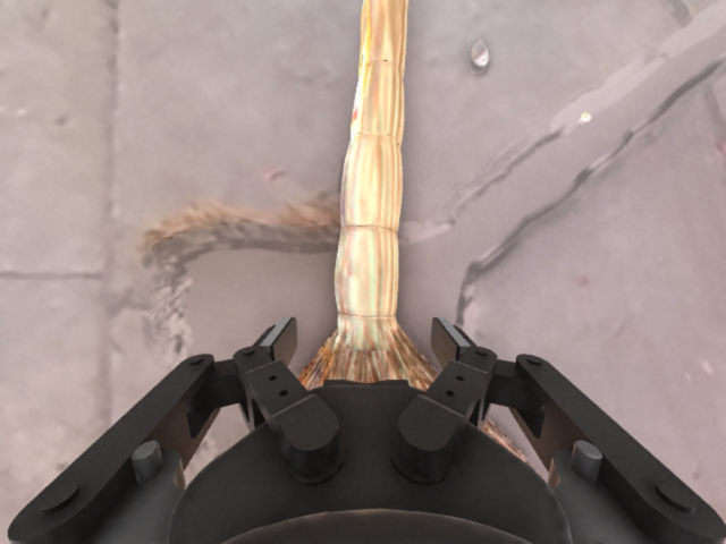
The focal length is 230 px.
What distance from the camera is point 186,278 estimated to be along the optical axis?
0.641ft

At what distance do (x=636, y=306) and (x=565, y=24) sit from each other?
10.77 inches

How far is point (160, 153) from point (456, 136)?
271 mm

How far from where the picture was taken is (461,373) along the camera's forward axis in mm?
78

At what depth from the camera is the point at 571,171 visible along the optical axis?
204mm

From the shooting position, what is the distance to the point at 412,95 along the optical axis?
0.215 metres

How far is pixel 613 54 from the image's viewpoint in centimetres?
21.8

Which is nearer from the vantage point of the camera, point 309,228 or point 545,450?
point 545,450

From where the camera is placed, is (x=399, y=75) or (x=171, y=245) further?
(x=171, y=245)

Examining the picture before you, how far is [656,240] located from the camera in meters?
0.196

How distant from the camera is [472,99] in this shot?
8.42 inches

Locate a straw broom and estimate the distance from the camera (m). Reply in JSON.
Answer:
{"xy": [365, 248], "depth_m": 0.152}

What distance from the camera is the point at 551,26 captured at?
22.3cm

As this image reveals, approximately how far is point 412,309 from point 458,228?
0.268 ft

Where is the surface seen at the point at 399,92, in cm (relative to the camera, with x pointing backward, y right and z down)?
(-17.4, 2.8, -13.6)

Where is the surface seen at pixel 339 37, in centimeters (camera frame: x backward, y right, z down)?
(-22.3, -2.3, -22.8)

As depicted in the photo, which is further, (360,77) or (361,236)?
(360,77)

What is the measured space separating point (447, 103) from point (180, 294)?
0.292 m
